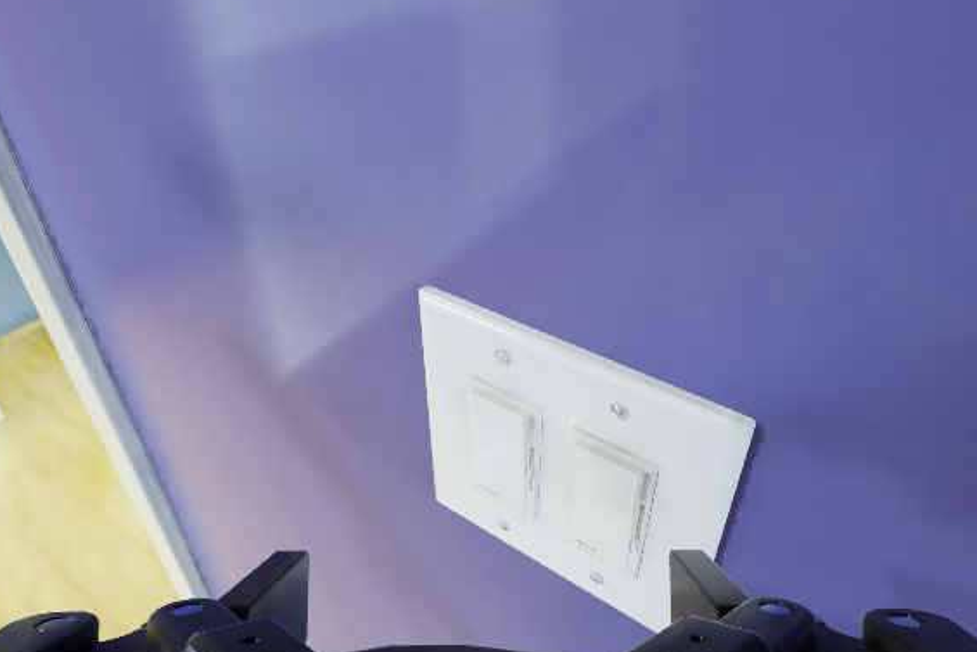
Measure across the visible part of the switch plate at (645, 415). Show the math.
True size: about 12.5 cm
Edges: (429, 412), (722, 532)
Size in the image = sqrt((722 - 429)^2 + (532 - 412)^2) = 317 px
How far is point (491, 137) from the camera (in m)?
0.201
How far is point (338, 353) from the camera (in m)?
0.316
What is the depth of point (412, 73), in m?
0.207
